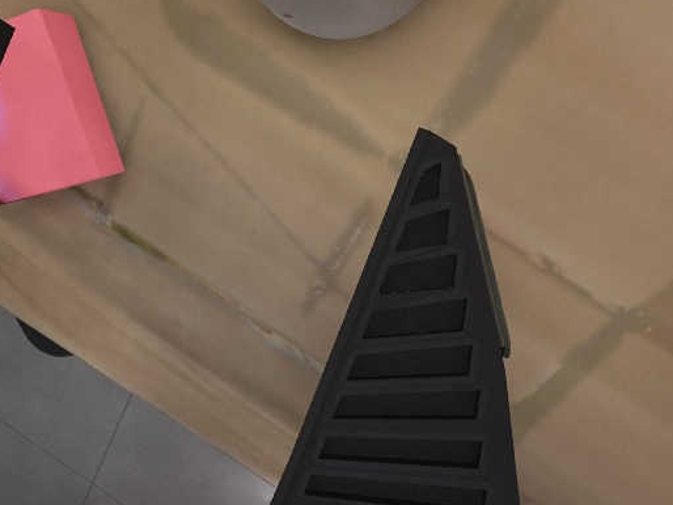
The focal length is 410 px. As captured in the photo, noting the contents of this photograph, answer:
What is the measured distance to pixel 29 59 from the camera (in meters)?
0.12

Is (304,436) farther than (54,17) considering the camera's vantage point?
No

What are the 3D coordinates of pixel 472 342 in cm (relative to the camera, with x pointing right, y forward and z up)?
(1.4, 4.2, -0.9)

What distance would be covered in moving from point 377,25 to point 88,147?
3.44 inches

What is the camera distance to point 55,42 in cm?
11.2

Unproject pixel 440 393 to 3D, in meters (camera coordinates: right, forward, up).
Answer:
(0.011, 0.044, -0.015)

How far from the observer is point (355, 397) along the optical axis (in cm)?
4.5

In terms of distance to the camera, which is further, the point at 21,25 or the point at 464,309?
the point at 21,25

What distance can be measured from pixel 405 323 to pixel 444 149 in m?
0.02

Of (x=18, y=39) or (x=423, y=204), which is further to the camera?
(x=18, y=39)

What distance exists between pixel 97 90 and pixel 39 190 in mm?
36

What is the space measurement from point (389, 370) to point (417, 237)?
0.01 metres

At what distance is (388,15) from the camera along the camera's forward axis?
9.0 cm

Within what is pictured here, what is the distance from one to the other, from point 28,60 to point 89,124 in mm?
22

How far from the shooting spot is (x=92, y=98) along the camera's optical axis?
0.12 m

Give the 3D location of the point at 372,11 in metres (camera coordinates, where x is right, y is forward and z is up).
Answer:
(0.007, 0.085, 0.049)

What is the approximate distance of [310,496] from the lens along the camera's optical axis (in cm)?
4.4

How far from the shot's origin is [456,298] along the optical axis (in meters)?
0.04

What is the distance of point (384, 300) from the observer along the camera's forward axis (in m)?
0.04

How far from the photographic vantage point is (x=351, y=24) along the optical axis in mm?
89
